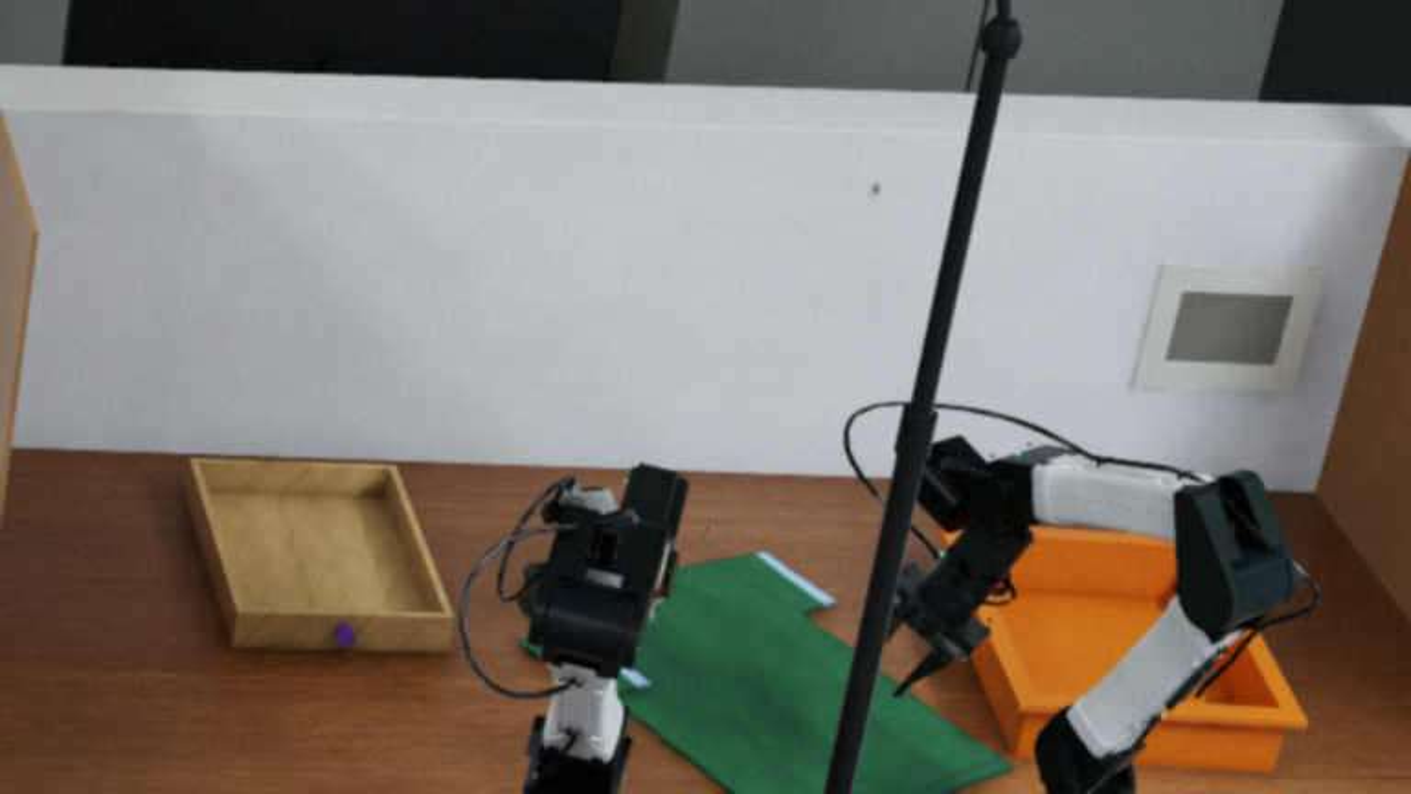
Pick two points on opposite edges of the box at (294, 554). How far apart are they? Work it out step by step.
Physical span ~ 22.3 cm
Endpoints: (202, 552), (431, 557)
Span in the image = sqrt((431 - 202)**2 + (557 - 552)**2) = 229 px
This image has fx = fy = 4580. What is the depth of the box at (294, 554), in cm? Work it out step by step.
Depth = focal length * physical span / span in the image = 4580 * 22.3 / 229 = 446.0 cm
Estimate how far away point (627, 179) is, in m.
4.626
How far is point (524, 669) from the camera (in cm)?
440.0
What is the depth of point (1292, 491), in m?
5.031
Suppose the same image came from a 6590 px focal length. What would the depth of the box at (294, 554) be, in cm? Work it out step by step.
Depth = focal length * physical span / span in the image = 6590 * 22.3 / 229 = 641.7 cm
